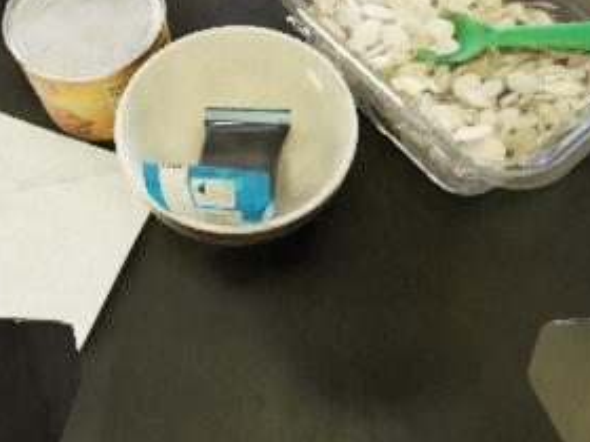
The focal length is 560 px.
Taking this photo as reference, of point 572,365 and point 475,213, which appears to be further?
point 475,213

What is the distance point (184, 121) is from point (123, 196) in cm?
5.4

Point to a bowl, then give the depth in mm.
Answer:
[319,93], 292 mm

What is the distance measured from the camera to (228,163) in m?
0.28

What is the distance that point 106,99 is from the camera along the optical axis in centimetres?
28.8

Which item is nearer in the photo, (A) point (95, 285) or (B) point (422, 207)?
(A) point (95, 285)

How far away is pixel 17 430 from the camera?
67mm

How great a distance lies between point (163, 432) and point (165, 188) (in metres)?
0.12

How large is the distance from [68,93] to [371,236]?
0.587 ft

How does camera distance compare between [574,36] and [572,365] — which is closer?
[572,365]

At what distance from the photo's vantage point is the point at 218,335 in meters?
0.29

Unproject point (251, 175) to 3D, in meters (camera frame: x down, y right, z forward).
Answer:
(-0.018, -0.017, 0.212)

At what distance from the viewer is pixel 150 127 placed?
11.31 inches

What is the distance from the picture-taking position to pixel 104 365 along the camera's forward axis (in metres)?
0.28

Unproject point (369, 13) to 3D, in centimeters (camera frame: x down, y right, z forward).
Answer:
(-11.6, 4.0, 30.9)

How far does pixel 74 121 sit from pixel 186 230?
4.48 inches

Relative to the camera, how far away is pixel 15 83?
1.102 ft

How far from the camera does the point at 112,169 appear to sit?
0.31m
